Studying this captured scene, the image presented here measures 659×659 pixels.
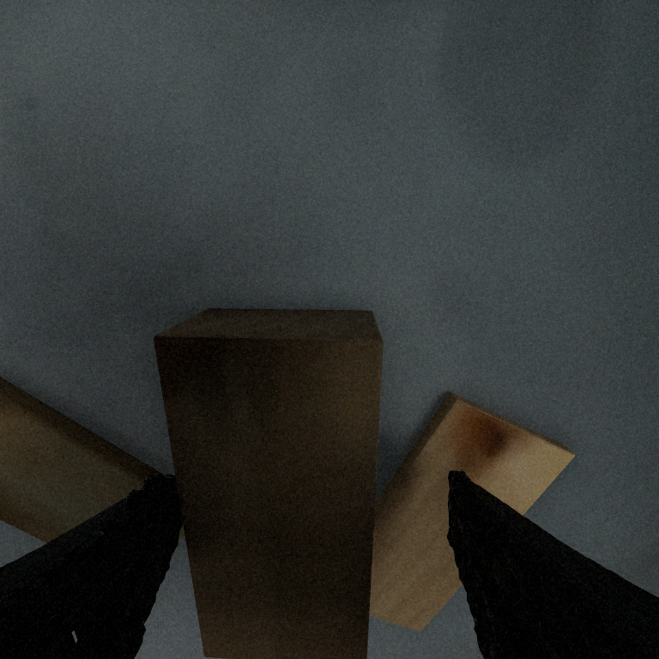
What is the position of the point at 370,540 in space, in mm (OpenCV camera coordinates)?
(10, 52, 78)

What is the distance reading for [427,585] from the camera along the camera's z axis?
0.122 metres

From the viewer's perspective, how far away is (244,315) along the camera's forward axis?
3.30 inches

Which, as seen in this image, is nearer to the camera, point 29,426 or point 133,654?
point 133,654

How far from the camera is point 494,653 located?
0.064 meters

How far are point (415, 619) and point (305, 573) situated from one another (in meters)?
0.082

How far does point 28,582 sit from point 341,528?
5.8cm

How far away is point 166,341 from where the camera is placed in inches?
2.62

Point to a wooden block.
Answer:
(251, 417)

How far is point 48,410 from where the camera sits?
3.96 inches

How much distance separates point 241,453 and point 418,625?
0.122 metres

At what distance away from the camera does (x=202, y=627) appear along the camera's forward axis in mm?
90

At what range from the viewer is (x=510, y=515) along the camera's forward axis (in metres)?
0.066

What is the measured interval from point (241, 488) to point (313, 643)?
0.055 meters

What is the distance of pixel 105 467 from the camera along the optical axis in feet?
0.338

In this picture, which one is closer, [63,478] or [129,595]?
[129,595]

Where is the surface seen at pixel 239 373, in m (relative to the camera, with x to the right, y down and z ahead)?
(-0.019, 0.009, 0.068)
